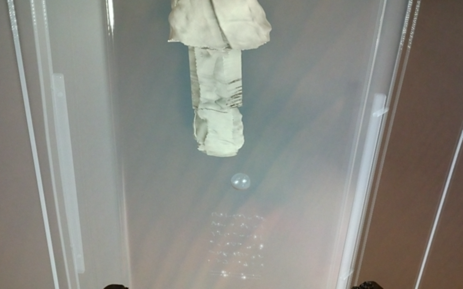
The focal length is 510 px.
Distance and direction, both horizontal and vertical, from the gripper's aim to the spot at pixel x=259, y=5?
0.3 centimeters to the right, 3.0 centimeters up.
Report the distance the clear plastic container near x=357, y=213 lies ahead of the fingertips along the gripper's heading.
Approximately 11.7 centimeters.
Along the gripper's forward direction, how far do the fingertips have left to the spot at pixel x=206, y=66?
Approximately 10.9 centimeters.
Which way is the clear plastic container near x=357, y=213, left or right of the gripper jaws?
Right.
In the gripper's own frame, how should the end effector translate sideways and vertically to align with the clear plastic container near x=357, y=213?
4.8 centimeters to the right, 6.1 centimeters down.
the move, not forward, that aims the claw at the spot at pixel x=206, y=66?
1.6 centimeters to the left, 0.9 centimeters up.
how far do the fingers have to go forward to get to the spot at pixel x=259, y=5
Approximately 11.2 centimeters.
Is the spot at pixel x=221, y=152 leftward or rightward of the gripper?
Left.
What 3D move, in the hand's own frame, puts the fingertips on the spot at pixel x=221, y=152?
1.1 centimeters to the left, 2.8 centimeters down, 11.0 centimeters forward.
